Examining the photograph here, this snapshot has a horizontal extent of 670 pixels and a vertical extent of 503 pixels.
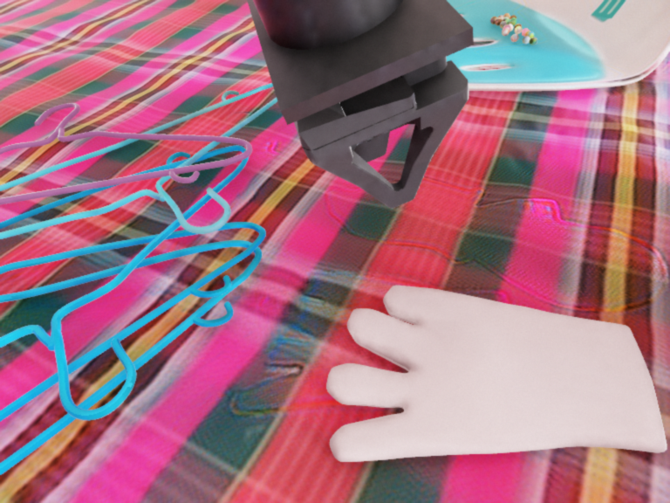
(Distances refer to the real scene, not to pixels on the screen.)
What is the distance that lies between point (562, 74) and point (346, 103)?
44.7 centimetres

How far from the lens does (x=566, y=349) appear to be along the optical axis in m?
0.26

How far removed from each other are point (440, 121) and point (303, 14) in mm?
68

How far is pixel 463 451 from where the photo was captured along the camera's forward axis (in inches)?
9.14

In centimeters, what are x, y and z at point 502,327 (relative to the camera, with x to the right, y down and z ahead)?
(10.5, 4.8, 27.3)

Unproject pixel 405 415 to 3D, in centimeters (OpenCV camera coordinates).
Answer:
(3.9, 9.2, 24.4)

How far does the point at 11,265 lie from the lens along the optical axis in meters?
0.34

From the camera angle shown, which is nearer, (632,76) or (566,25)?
(632,76)

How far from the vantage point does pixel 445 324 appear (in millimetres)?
280

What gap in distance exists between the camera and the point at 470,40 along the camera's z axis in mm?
138

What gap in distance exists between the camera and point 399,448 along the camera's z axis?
23.3 centimetres

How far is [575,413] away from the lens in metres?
0.24

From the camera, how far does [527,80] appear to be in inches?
19.24

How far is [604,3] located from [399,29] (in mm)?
636

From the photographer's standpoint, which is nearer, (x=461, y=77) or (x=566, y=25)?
(x=461, y=77)

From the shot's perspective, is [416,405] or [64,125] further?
[64,125]

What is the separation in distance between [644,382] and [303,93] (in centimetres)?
24.4
